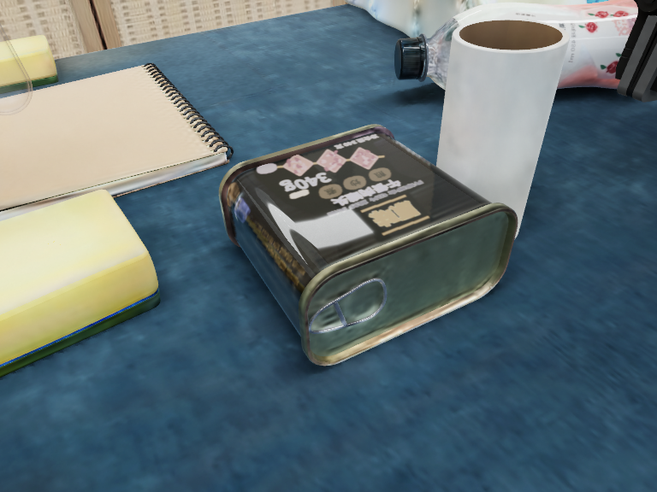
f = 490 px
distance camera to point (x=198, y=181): 312 mm
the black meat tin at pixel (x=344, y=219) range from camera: 194 mm
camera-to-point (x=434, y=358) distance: 200 mm
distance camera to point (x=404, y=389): 188 mm
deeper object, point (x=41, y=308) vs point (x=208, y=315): Point (x=208, y=315)
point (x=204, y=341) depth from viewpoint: 209 mm
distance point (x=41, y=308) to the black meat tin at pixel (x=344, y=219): 125 mm
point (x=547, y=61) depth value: 194 mm
